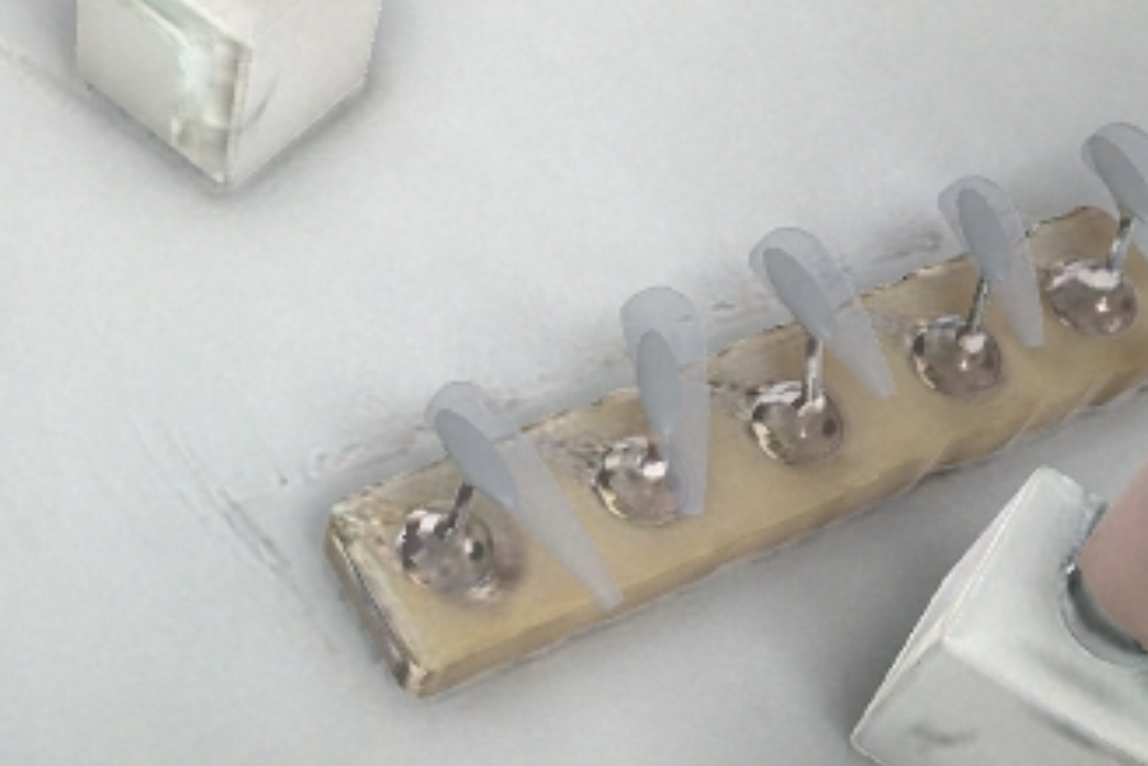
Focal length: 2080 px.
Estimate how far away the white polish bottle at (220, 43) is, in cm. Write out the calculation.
Actual span ≈ 3.7 cm
Endpoints: (77, 43), (371, 43)
Span in pixels = 371 − 77 = 294 px
Distance = focal length × actual span / span in pixels = 2080 × 3.7 / 294 = 26.2 cm
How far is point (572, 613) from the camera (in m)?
0.229
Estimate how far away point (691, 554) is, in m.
0.234
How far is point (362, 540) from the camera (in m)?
0.230
